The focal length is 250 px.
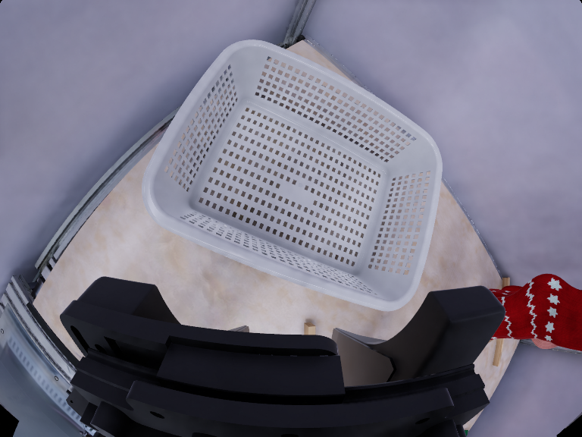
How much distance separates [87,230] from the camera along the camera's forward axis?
28.5cm

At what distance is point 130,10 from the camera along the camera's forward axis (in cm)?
15.8

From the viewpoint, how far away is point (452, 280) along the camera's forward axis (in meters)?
0.445

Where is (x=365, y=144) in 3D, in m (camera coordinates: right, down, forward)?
(0.122, -0.120, 0.382)

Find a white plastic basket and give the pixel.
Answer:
(423, 150)

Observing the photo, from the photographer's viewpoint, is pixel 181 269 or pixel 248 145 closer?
pixel 181 269

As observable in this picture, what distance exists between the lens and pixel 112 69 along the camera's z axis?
0.209 m

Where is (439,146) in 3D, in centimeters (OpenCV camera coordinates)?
(30.2, -14.5, 42.9)

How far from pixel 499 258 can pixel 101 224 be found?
0.851 meters

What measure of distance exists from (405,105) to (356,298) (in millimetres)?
379

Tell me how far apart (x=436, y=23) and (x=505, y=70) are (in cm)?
12.5

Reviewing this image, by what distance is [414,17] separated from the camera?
263 mm

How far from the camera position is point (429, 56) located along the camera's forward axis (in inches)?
11.91

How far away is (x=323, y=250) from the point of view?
0.372 meters

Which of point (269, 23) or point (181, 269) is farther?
point (269, 23)

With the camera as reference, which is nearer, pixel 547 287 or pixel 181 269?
pixel 547 287

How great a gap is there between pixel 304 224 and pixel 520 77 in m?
0.409

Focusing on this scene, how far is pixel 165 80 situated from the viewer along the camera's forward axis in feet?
1.037
